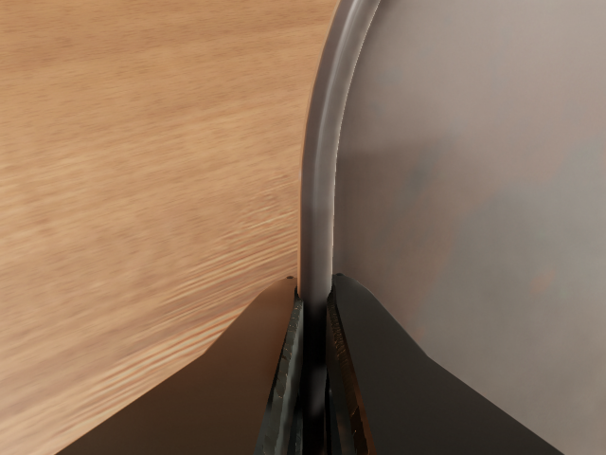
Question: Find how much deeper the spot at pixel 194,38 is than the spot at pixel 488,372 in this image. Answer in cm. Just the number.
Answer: 18.0

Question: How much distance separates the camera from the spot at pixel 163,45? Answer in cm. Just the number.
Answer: 31.4

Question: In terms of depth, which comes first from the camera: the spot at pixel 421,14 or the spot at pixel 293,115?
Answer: spot at pixel 421,14

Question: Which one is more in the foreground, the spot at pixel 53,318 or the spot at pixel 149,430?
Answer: spot at pixel 149,430

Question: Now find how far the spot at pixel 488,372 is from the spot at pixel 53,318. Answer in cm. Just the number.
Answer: 17.2

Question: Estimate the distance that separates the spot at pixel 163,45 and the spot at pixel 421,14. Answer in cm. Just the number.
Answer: 24.5

